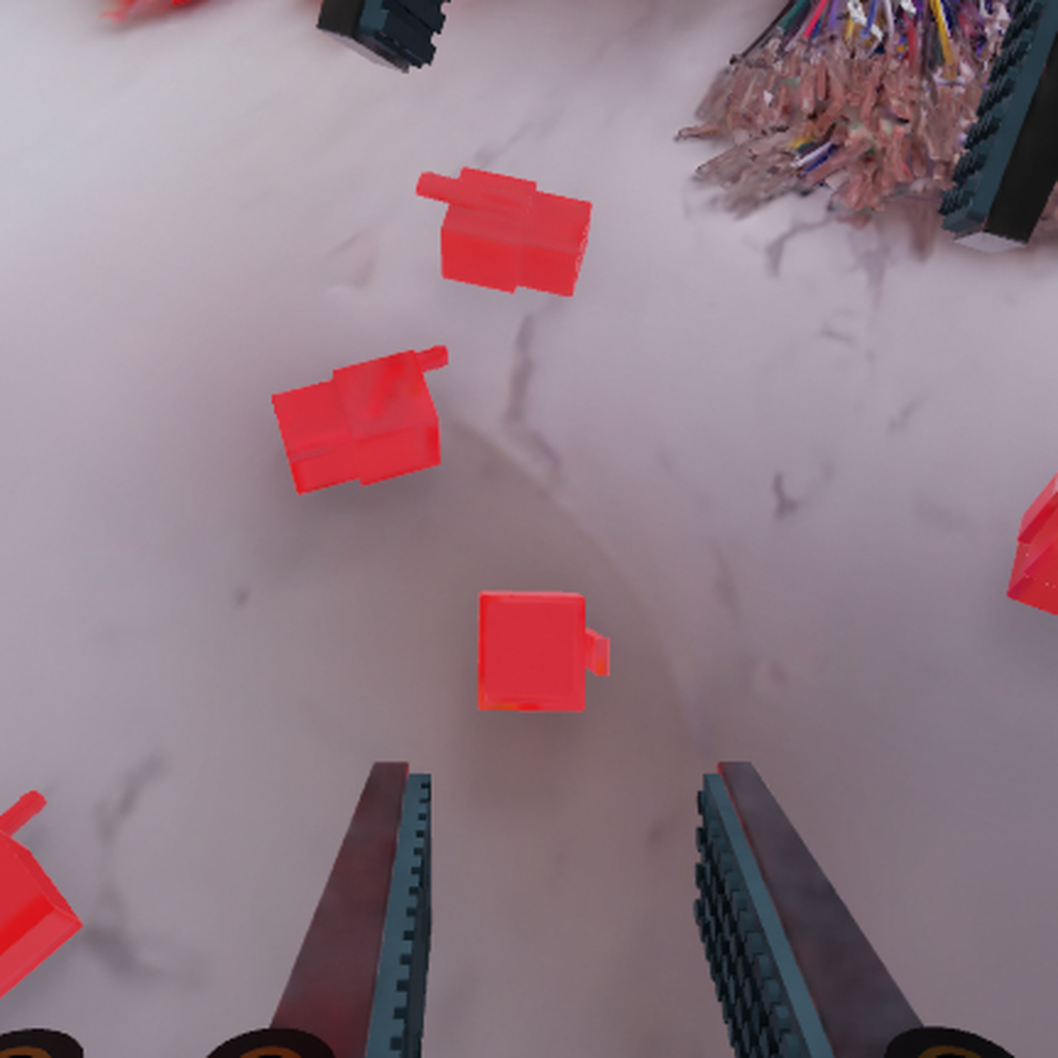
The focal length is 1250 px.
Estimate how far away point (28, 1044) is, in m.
0.103
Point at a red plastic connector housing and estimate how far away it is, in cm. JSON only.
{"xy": [515, 253], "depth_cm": 25.5}
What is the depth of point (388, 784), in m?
0.161
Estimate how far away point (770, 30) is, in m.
0.303
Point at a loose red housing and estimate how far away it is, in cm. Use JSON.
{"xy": [1, 914], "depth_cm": 18.7}
